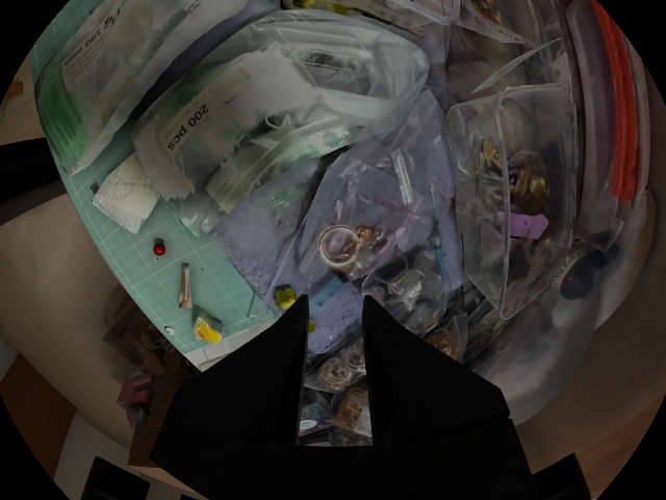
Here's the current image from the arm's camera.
lateral/vertical alignment correction for the bag at 392,201
Use a full sentence. For the TCP to aim directly at the bag at 392,201, the required in-plane correction is 1.7 inches to the right and 0.9 inches up.
fingertips to the brownish tapered strip at 186,302, forward component along the tool axis only? Use a full sentence. The along-axis distance from the fingertips to the brownish tapered strip at 186,302 works out to 2.1 inches.
If I want the fingers aimed exactly at the point at 322,73, how do I shift them without going forward? Use a full sentence. Centering the claw on the point at 322,73 means moving it 0.3 inches to the left and 4.3 inches up.
how much do we translate the arm in the plane at right angles to the fingers to target the clear zip bag at 254,125
Use a full sentence. To point right at the clear zip bag at 254,125, I need to shift 1.7 inches to the left and 3.1 inches up.
Which gripper-frame move puts the fingers right at the point at 355,141? Use a full sentence. The displacement from the fingertips to the point at 355,141 in the end-effector frame is 0.5 inches to the right, 2.6 inches up and 3.1 inches forward.
How far left/right must the TCP travel to sit in line with the brownish tapered strip at 186,302? Use a full sentence. In the left-right direction, the brownish tapered strip at 186,302 is displaced from the claw by 5.0 inches to the left.
Quick check: fingertips to the point at 390,279, along the approach axis, how far? Use a full sentence. The forward offset of the point at 390,279 from the gripper's fingertips along the approach axis is 3.0 inches.
If the hand keeps moving straight where it points, how far until the fingertips are level with the bag at 392,201? Use a full sentence. The axial distance from the jaws to the bag at 392,201 is 3.4 inches.
